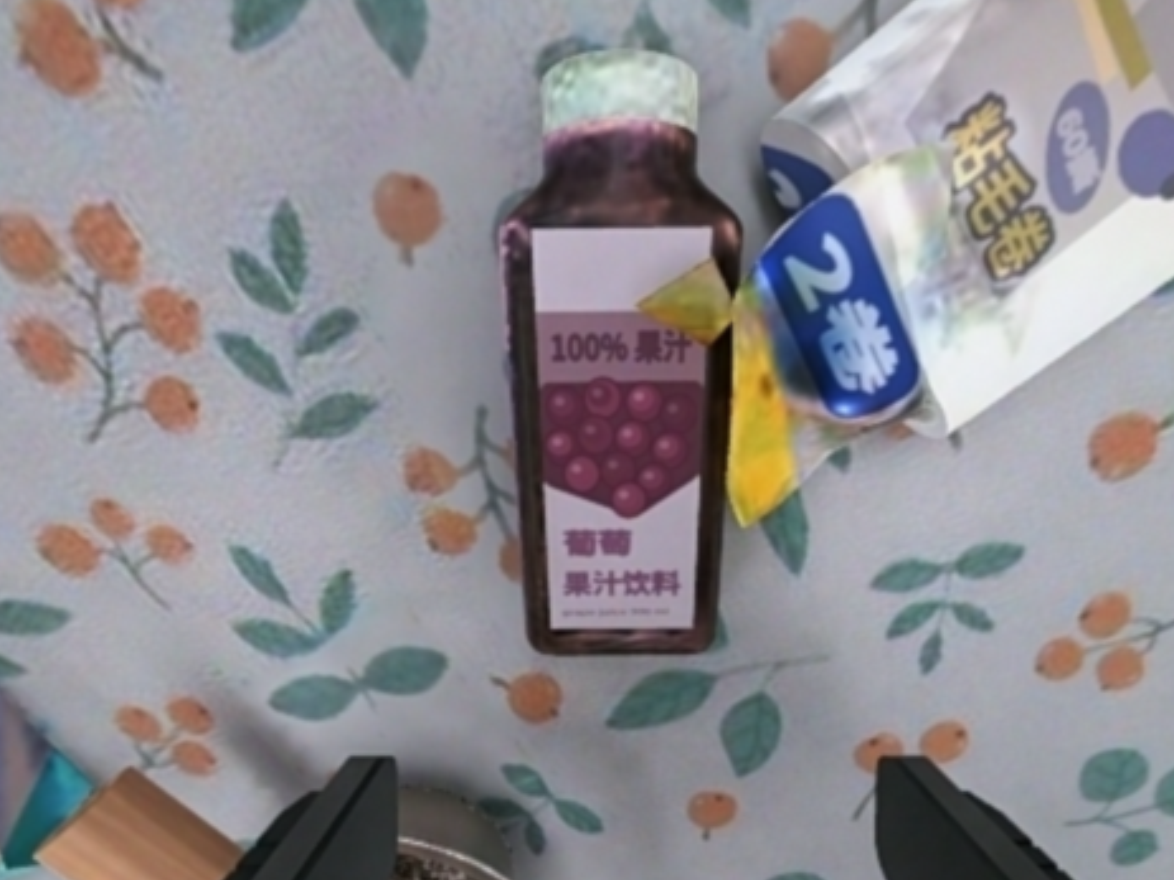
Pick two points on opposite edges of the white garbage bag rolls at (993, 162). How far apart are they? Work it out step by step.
Physical size: about 9.0 cm
Edges: (882, 28), (1120, 314)
Size in pixels = sqrt((1120 - 882)^2 + (314 - 28)^2) = 372 px
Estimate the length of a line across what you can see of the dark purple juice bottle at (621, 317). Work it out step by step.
Physical size: about 14.5 cm
Edges: (621, 119), (621, 656)
Size in pixels = 656 - 119 = 537 px
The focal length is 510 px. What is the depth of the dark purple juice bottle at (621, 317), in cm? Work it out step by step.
Depth = focal length * physical size / size in pixels = 510 * 14.5 / 537 = 13.8 cm
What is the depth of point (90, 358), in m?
0.172
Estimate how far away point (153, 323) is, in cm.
16.8
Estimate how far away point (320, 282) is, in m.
0.164
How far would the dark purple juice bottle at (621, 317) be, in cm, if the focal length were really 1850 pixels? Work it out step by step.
Depth = focal length * physical size / size in pixels = 1850 * 14.5 / 537 = 50.0 cm
